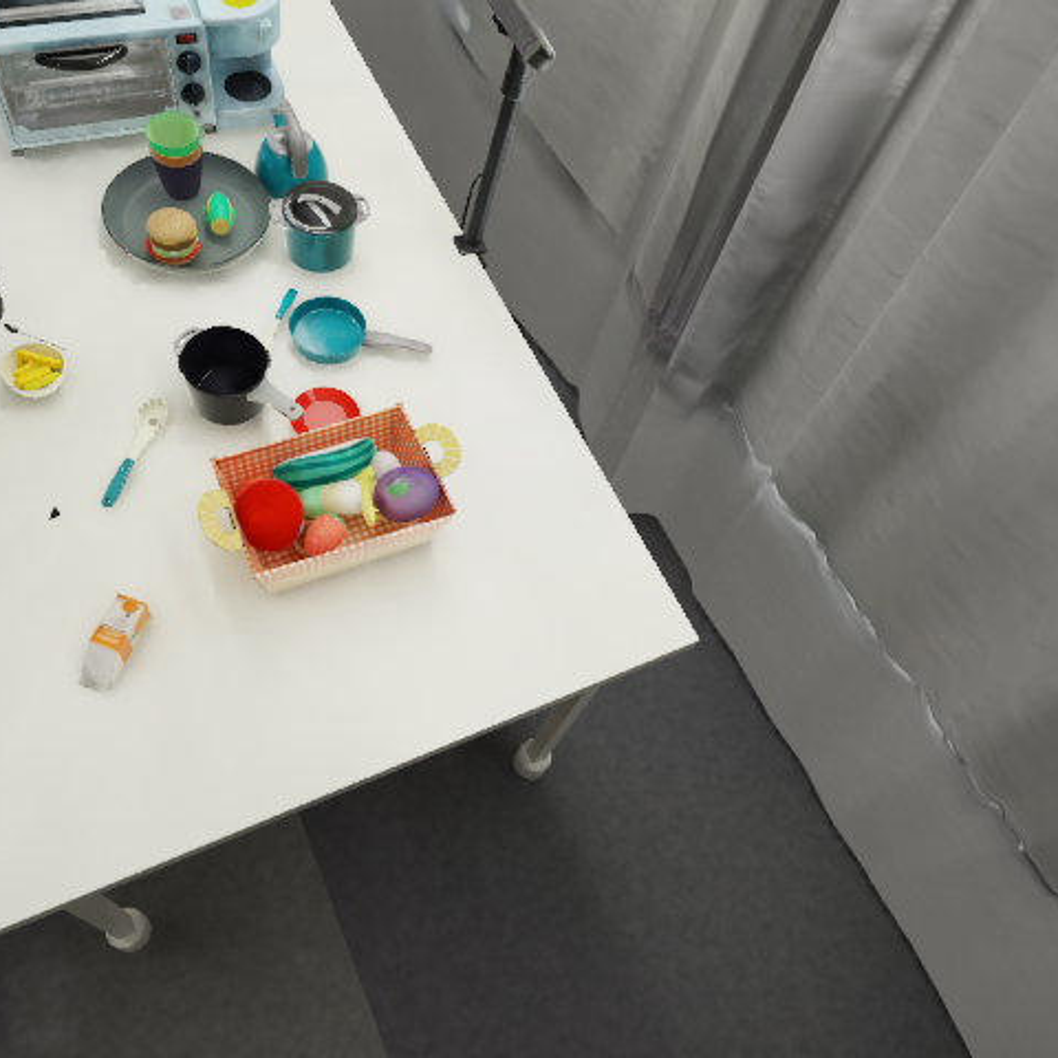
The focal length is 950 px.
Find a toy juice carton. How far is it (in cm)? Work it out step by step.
Location: (104, 640)
Endpoints: (86, 687), (137, 599)
Size in pixels = sqrt((137 - 86)**2 + (687 - 599)**2) = 102 px
Physical size ~ 11.7 cm
Distance from the camera = focal length * physical size / size in pixels = 950 * 11.7 / 102 = 109.0 cm
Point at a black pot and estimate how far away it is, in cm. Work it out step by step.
Location: (241, 386)
Endpoints: (235, 328), (242, 422)
Size in pixels = sqrt((242 - 235)**2 + (422 - 328)**2) = 94 px
Physical size ~ 13.0 cm
Distance from the camera = focal length * physical size / size in pixels = 950 * 13.0 / 94 = 131.4 cm
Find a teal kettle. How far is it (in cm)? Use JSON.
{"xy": [267, 164], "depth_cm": 149.0}
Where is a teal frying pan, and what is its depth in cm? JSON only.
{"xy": [322, 318], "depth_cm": 142.6}
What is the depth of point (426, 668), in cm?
118.3
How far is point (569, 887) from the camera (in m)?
1.834
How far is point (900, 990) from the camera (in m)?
1.822
